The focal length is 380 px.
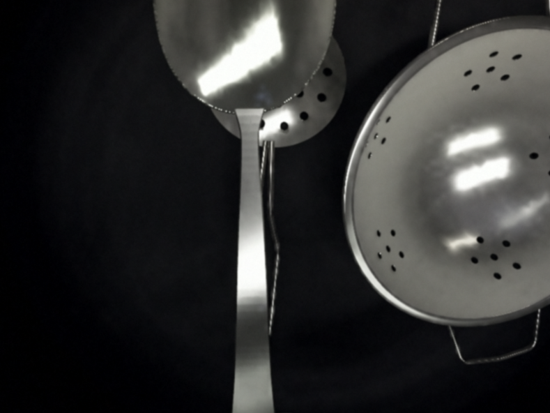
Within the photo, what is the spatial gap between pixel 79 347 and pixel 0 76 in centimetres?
11.2

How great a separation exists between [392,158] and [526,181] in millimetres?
53

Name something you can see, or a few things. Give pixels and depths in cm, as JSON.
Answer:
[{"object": "steel spoon", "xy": [263, 27], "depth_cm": 8.7}, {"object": "metal kitchen utensil", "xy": [458, 192], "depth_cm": 16.5}]

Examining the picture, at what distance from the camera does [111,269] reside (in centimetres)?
16.7

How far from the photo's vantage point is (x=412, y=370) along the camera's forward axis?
0.19 m

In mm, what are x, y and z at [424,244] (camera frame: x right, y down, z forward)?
(60, 16, 160)

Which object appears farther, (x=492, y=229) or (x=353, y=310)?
(x=353, y=310)

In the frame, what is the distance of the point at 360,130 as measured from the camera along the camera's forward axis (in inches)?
4.56

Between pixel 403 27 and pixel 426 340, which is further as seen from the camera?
pixel 426 340

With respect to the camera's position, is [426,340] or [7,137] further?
[426,340]

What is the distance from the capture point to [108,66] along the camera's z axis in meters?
0.14

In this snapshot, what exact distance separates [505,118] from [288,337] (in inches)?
5.09

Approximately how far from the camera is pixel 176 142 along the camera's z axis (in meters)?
0.15

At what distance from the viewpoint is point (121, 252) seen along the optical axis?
6.53 inches

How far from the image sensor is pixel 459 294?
148mm

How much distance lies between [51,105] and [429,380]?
8.12 inches

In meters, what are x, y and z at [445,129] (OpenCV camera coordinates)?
(0.066, -0.030, 0.156)

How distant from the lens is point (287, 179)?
0.532 feet
